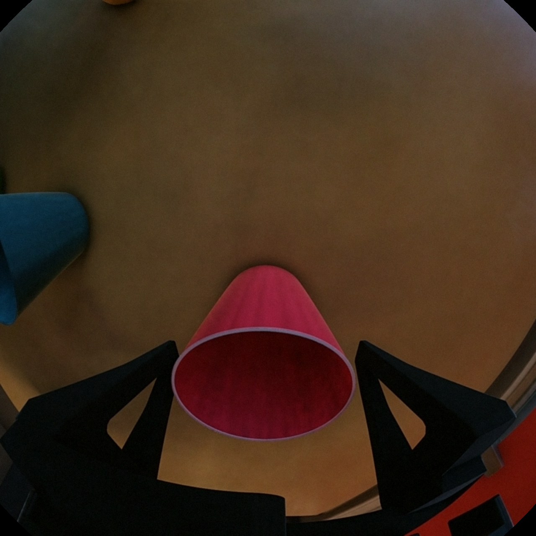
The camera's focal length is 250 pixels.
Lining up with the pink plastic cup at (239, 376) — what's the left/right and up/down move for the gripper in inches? 0.7 inches to the left, 1.4 inches down
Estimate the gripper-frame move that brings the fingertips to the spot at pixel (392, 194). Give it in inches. 3.2 inches to the right, 2.8 inches up, 2.5 inches forward
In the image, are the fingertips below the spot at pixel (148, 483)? No
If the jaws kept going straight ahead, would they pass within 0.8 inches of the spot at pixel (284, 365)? No
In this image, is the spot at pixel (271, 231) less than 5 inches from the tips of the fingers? Yes
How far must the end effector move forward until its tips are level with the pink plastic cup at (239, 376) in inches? Roughly 0.6 inches
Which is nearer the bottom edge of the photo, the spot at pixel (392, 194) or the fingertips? The fingertips
